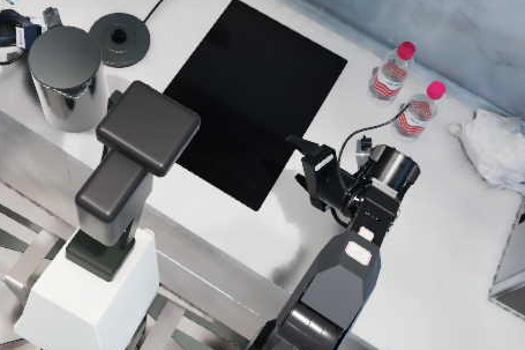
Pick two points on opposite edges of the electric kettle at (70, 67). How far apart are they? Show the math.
True size ≈ 13.0 cm
Endpoints: (33, 80), (101, 58)
Apparent size = √((101 - 33)² + (80 - 58)²) = 71 px
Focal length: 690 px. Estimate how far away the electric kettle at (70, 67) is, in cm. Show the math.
Depth = focal length × true size / apparent size = 690 × 13.0 / 71 = 126.3 cm
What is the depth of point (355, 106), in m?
1.56
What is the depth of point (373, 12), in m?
1.54
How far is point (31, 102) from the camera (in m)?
1.48
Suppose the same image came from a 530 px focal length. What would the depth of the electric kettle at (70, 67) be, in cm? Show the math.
Depth = focal length × true size / apparent size = 530 × 13.0 / 71 = 97.0 cm
